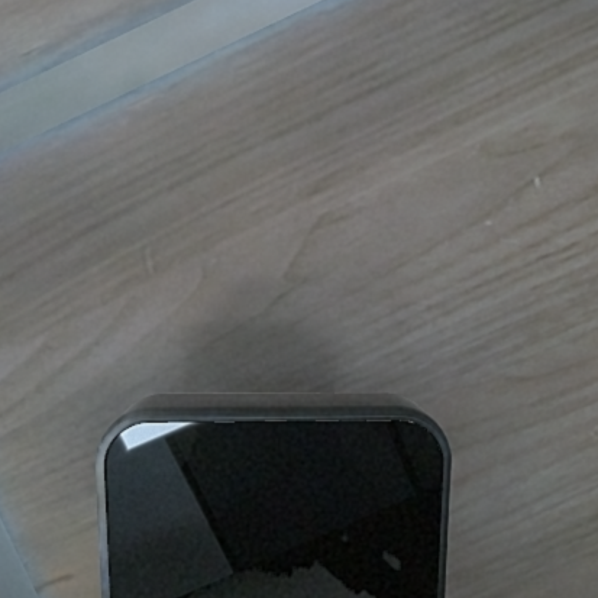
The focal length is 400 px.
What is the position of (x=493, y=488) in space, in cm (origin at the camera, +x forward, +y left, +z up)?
(15.7, -7.4, -7.2)

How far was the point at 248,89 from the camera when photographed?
0.140m

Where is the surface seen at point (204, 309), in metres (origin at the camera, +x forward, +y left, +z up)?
(0.144, 0.035, -0.004)

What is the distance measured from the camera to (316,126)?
14.2 centimetres

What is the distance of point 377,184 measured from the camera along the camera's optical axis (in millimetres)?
145

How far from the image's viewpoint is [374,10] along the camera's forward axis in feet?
0.462

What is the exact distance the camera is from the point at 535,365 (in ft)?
0.505

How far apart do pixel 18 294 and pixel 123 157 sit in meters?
0.063

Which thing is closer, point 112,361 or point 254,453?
point 254,453

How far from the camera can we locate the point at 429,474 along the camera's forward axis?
9.0cm

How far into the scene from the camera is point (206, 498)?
8.6 centimetres

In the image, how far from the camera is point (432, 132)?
0.477ft

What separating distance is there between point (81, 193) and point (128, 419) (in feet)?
0.309

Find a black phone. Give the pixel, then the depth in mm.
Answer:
(303, 568), 89 mm

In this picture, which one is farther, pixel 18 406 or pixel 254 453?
pixel 18 406

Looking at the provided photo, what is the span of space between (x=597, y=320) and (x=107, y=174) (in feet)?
0.612

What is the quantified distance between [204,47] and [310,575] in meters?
0.162
